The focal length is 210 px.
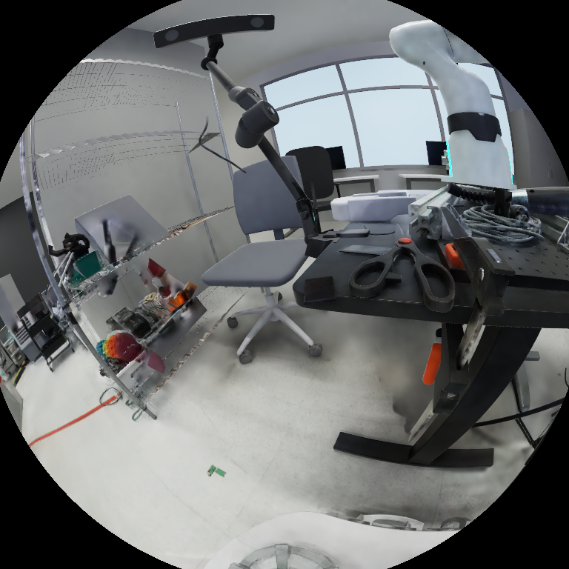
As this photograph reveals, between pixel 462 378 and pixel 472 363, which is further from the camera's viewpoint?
pixel 472 363

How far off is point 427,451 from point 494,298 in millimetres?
577

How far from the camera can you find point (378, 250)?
222 mm

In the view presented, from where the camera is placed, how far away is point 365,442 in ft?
1.71

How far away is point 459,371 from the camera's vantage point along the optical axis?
11.2 cm

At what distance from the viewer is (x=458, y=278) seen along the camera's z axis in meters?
0.13

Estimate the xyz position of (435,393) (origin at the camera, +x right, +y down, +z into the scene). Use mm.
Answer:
(137, 99, 137)

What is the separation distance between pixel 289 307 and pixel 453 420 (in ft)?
3.24

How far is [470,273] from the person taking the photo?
10.7cm

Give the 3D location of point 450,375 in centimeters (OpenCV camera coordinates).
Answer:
(12.7, 7.0, 11.4)

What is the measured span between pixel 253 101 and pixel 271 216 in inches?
41.30

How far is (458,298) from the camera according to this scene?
119 mm

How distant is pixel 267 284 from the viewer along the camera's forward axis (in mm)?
790

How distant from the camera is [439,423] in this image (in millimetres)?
288

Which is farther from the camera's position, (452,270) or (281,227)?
(281,227)

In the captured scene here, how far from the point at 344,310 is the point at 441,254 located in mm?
122

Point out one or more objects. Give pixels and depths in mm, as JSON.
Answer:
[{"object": "black-handled utensil", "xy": [380, 261], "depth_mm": 178}, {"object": "office chair", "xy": [264, 258], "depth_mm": 942}, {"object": "coiled grey cable", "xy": [484, 221], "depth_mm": 170}]

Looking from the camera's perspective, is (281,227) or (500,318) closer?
(500,318)
